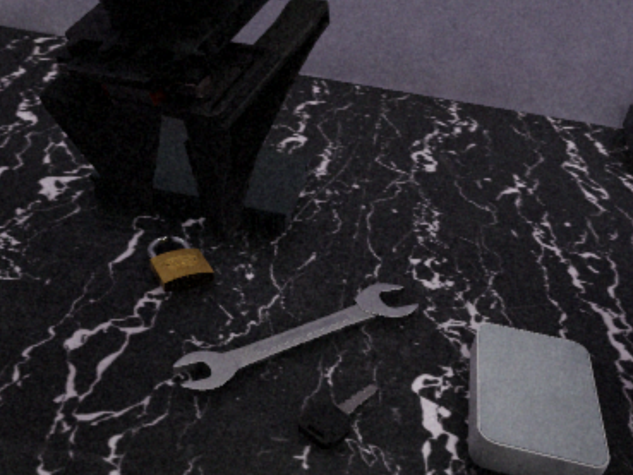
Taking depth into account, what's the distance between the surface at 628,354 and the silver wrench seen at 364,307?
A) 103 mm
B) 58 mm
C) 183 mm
C
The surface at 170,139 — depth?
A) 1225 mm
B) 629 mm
B
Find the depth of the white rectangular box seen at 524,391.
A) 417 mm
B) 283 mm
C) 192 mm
A
